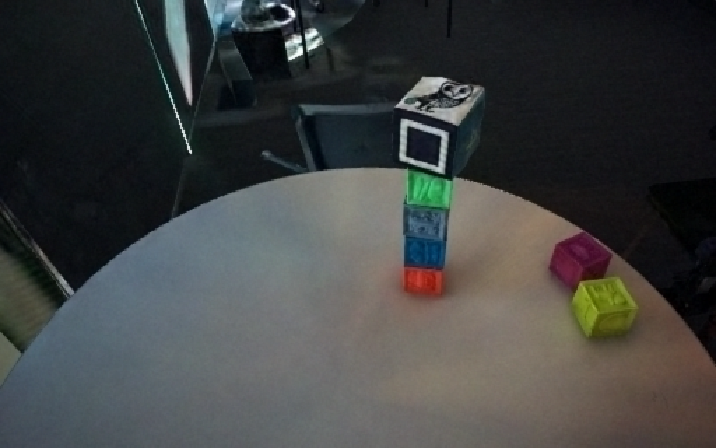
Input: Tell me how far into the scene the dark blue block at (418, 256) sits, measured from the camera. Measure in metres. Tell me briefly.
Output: Its depth is about 0.688 m.
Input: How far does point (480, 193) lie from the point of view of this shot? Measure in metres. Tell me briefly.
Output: 0.887 m, roughly.
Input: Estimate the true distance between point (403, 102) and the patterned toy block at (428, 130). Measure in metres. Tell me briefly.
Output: roughly 0.044 m
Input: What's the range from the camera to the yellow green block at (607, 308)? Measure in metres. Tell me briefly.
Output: That's 0.638 m.
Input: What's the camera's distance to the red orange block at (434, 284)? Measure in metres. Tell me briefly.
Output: It's 0.719 m away.
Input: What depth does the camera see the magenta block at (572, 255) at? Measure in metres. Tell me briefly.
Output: 0.705 m, roughly.
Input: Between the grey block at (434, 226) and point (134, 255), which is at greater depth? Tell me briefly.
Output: Probably point (134, 255).
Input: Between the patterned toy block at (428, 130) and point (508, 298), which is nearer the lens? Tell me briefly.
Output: I'd say the patterned toy block at (428, 130).
